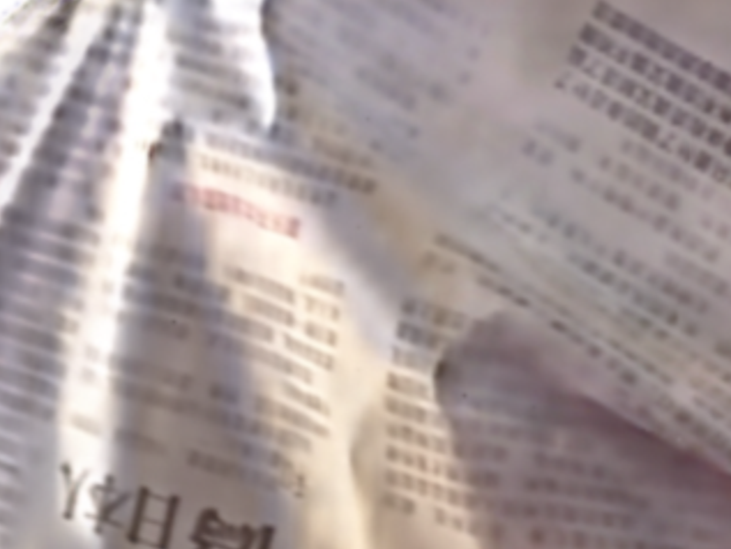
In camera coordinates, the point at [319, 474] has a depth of 47.9 centimeters.
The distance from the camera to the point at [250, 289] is 49.3 centimeters.
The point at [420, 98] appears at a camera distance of 48.7 centimeters.
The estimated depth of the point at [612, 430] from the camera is 45.1 centimeters.
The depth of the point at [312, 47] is 49.2 centimeters.
